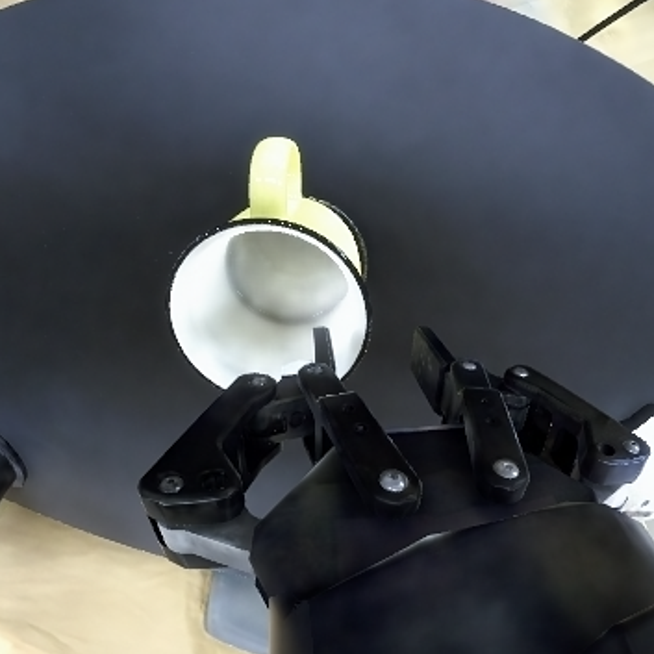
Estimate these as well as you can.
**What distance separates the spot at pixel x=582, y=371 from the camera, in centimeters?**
about 29.6 cm

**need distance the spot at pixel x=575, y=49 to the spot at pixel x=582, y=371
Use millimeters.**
about 253 mm

